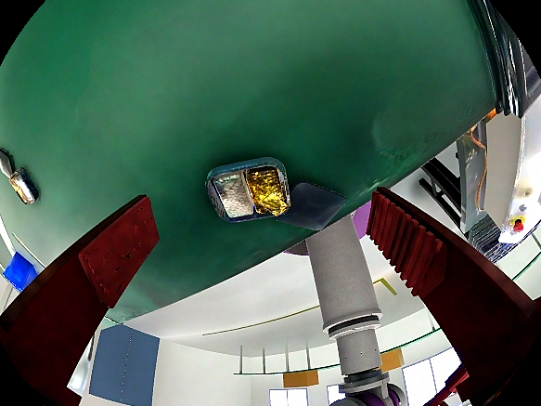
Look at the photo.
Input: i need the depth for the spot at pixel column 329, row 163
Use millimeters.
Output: 116 millimeters
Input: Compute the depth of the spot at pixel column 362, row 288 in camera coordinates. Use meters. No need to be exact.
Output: 0.44 meters
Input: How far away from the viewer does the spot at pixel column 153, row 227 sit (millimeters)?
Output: 79 millimeters
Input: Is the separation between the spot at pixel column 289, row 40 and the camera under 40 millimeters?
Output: No
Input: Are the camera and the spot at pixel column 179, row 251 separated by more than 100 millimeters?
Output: Yes
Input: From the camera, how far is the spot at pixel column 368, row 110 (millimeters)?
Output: 94 millimeters
